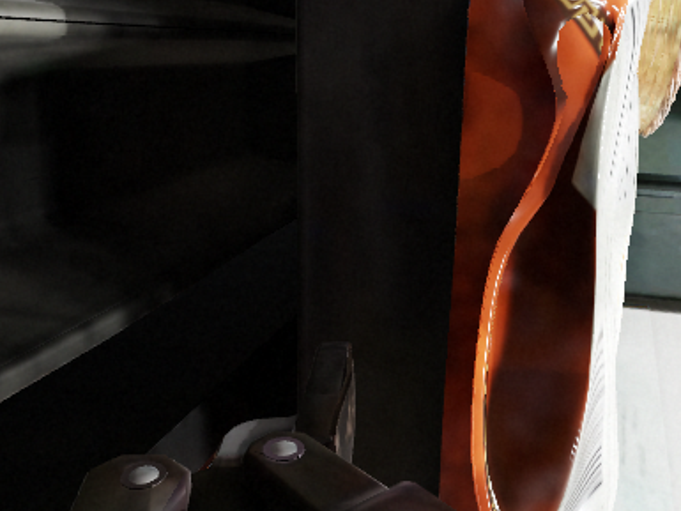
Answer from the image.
Measured from the camera, the point at x=432, y=83 is 16.6 centimetres away.
From the lens, the point at x=515, y=46 is about 13.3 centimetres away.
From the lens, the point at x=29, y=418 is about 20.2 centimetres away.
From where the picture was taken, the point at x=25, y=94 is about 21.0 centimetres away.
Going straight from the point at x=59, y=112 to the point at x=138, y=386 covers 7.8 centimetres.
From the look of it, the point at x=161, y=108 is 27.5 centimetres from the camera.
